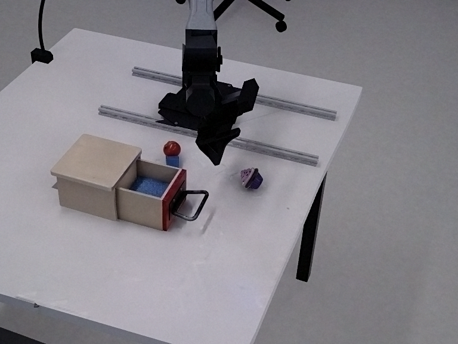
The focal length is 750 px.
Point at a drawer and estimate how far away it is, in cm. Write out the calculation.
Position in the image: (128, 210)
Edge pixels: (152, 228), (169, 165)
Size in the image = sqrt((169 - 152)**2 + (228 - 165)**2) = 65 px
Real size ~ 14.3 cm
Distance = focal length * real size / size in the image = 750 * 14.3 / 65 = 165.0 cm
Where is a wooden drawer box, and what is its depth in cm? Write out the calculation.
Position in the image: (90, 172)
Edge pixels: (81, 211), (103, 137)
Size in the image = sqrt((103 - 81)**2 + (211 - 137)**2) = 77 px
Real size ~ 17.3 cm
Distance = focal length * real size / size in the image = 750 * 17.3 / 77 = 168.5 cm
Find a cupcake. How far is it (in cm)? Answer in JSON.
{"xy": [253, 176], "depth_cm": 170.7}
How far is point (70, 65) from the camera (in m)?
2.121
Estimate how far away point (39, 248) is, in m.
1.556
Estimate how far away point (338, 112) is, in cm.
200.5
